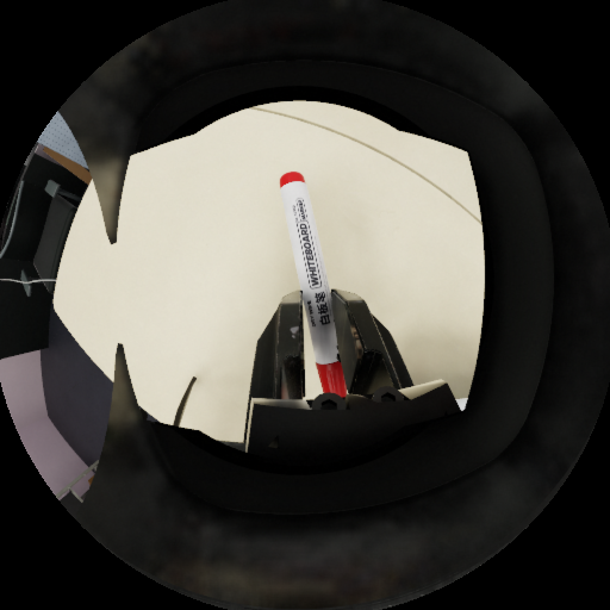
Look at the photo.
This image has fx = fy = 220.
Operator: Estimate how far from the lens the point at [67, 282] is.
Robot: The point at [67, 282] sits 19.1 cm from the camera.
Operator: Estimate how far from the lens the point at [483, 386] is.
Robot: The point at [483, 386] sits 1.2 cm from the camera.
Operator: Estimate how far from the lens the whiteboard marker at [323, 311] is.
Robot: The whiteboard marker at [323, 311] sits 10.4 cm from the camera.
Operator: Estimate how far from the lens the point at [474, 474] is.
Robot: The point at [474, 474] sits 1.4 cm from the camera.
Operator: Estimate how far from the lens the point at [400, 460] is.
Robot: The point at [400, 460] sits 1.3 cm from the camera.
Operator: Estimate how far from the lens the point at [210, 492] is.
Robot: The point at [210, 492] sits 1.3 cm from the camera.
